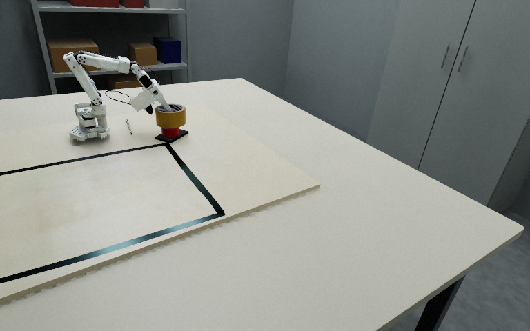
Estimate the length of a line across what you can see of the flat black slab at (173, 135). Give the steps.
True size ≈ 9.9 cm
Opposite edges: (159, 140), (188, 132)
Size in the image = √((188 - 159)² + (140 - 132)²) = 30 px
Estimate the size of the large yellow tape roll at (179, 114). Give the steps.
True size ≈ 8.7 cm
Opposite edges: (155, 115), (185, 115)
Size in the image = 185 - 155 = 30 px
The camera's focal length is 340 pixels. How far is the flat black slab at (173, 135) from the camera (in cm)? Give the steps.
Distance = focal length × true size / size in the image = 340 × 9.9 / 30 = 112.2 cm
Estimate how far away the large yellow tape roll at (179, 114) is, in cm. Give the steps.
Distance = focal length × true size / size in the image = 340 × 8.7 / 30 = 98.6 cm
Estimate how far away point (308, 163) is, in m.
1.03
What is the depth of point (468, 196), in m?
2.00
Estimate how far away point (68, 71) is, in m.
2.39
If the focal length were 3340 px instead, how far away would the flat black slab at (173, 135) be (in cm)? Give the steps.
Distance = focal length × true size / size in the image = 3340 × 9.9 / 30 = 1102.2 cm
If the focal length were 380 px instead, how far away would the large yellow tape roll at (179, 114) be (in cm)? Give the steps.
Distance = focal length × true size / size in the image = 380 × 8.7 / 30 = 110.2 cm
